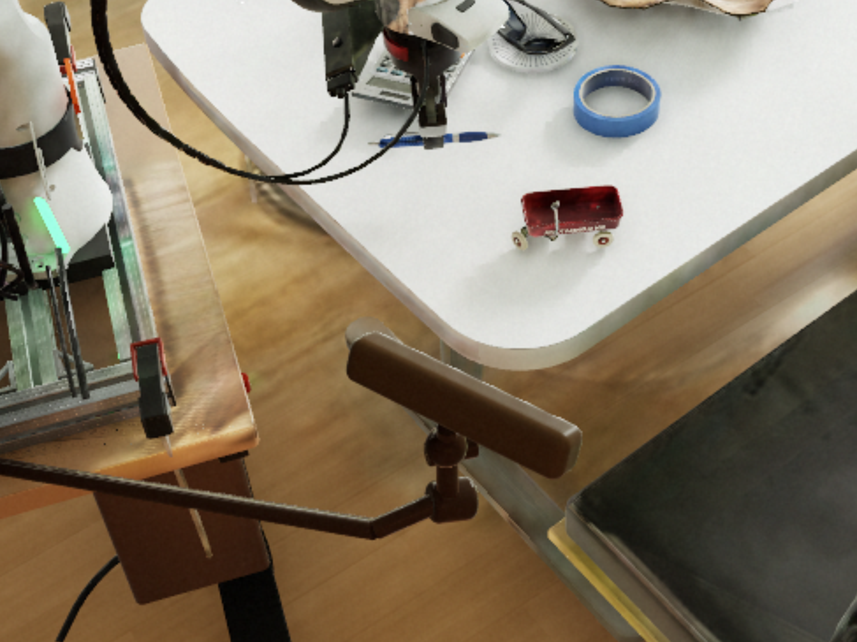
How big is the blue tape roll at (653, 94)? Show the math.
Physical span ≈ 9.3 cm
Edge pixels: (573, 101), (659, 101)
Span in the image = 659 − 573 = 86 px
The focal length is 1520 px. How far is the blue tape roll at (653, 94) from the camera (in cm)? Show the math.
Depth = focal length × physical span ÷ span in the image = 1520 × 9.3 ÷ 86 = 164.4 cm
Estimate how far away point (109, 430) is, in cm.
142.6
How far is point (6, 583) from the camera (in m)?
2.210
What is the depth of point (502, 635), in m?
2.082
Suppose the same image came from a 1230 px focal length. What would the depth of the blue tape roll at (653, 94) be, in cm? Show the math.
Depth = focal length × physical span ÷ span in the image = 1230 × 9.3 ÷ 86 = 133.0 cm
